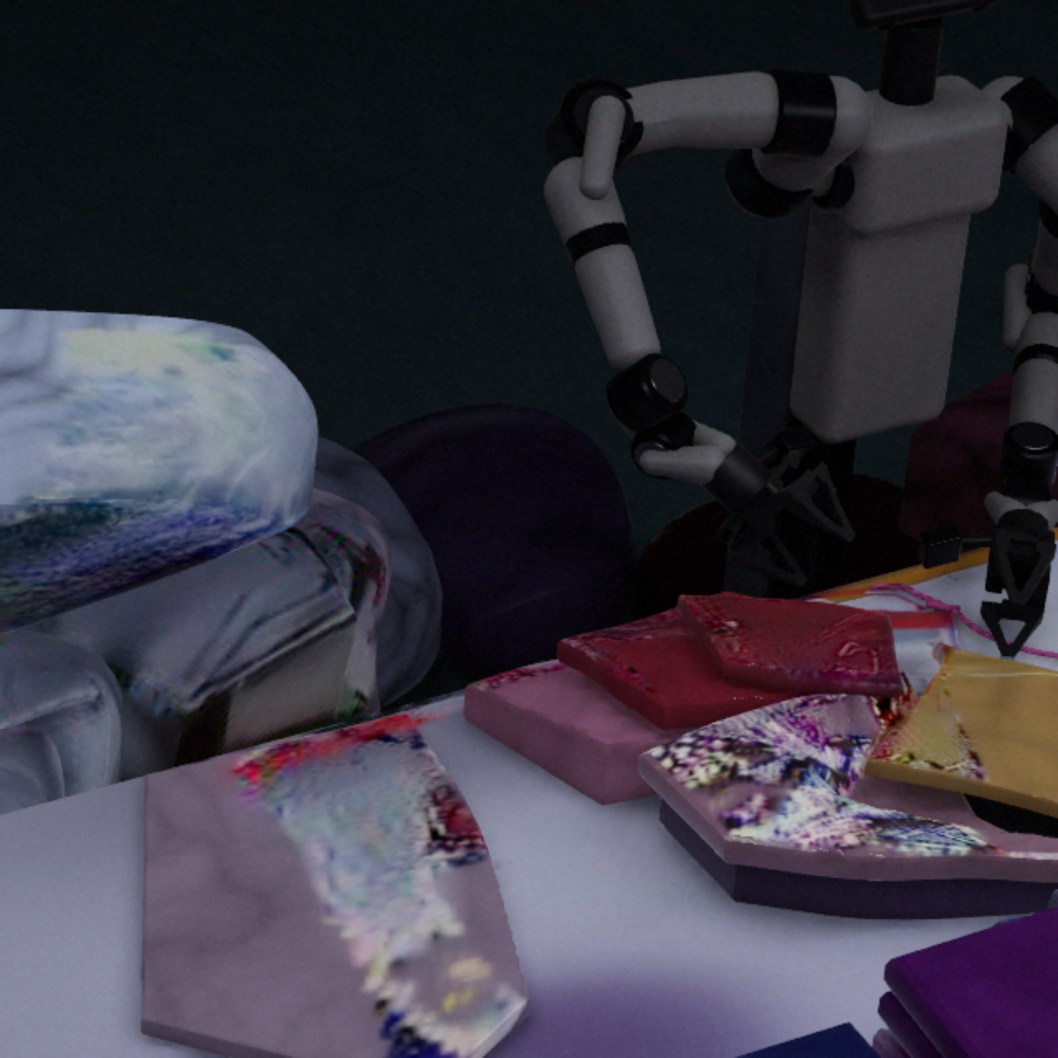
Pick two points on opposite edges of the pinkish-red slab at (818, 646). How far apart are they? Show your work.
Real size ~ 20.7 cm
Edges: (696, 638), (895, 652)
Size in the image = sqrt((895 - 696)**2 + (652 - 638)**2) = 199 px
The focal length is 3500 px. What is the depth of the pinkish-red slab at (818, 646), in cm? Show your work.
Depth = focal length * real size / size in the image = 3500 * 20.7 / 199 = 364.1 cm
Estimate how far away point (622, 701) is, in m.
3.547
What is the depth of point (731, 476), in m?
3.462
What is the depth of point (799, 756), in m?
3.453
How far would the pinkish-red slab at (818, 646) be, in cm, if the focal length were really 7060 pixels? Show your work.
Depth = focal length * real size / size in the image = 7060 * 20.7 / 199 = 734.4 cm
